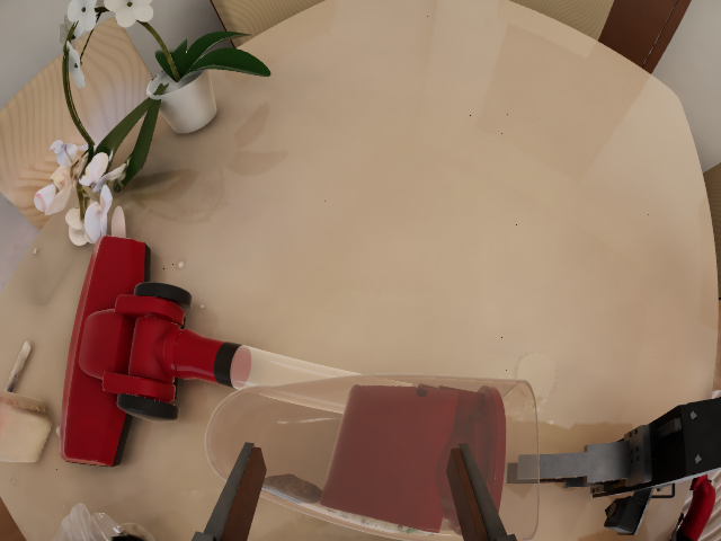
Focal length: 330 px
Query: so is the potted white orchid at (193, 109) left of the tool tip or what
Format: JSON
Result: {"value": true}
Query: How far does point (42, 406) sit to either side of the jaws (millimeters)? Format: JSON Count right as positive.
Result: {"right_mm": -357}
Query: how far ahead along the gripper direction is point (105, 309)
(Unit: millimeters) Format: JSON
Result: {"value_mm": 144}
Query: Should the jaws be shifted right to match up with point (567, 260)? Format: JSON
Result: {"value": true}
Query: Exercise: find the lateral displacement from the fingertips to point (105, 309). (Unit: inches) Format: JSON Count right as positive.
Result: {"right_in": -9.7}
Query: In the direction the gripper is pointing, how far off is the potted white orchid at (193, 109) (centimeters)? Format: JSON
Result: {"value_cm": 31.7}
